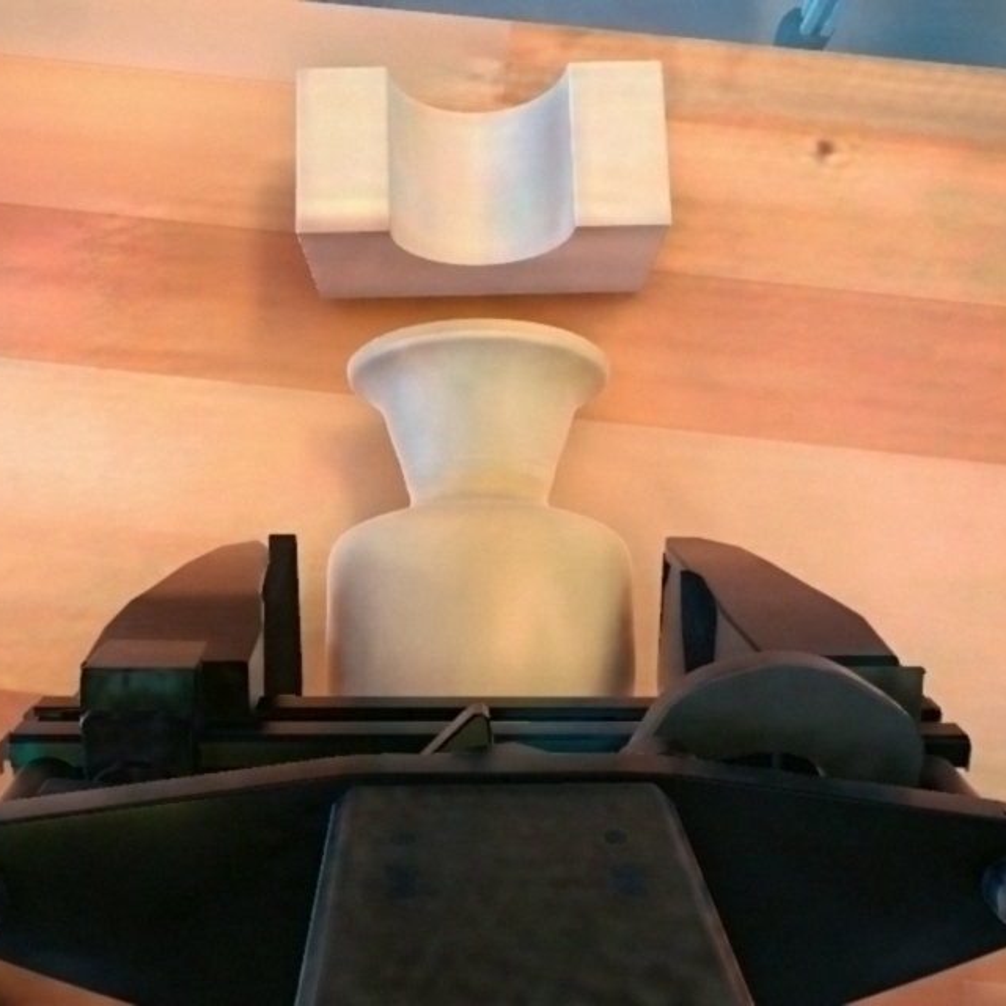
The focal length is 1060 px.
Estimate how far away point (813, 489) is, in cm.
19.2
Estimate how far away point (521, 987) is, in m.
0.07
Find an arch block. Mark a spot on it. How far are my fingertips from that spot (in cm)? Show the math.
Where the fingertips would meet: at (482, 623), depth ≈ 15.6 cm
Arch block: at (461, 186), depth ≈ 18.6 cm
Forward = object depth - fingertip depth = 18.6 - 15.6 = 3.0 cm
Right of the fingertips ≈ -0.3 cm
Down from the fingertips ≈ -7.3 cm
Straight-line distance = √(forward² + right² + down²) = √(3.0² + (-0.3)² + (-7.3)²) = 7.9 cm
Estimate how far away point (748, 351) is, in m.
0.20
